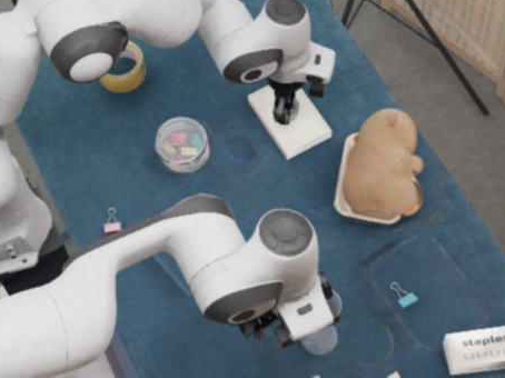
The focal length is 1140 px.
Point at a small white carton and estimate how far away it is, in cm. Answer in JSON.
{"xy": [462, 351], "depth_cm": 196.9}
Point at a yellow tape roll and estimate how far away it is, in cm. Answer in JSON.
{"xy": [110, 82], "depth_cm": 233.3}
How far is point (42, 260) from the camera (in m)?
2.186
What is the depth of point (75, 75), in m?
1.684
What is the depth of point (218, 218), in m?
1.532
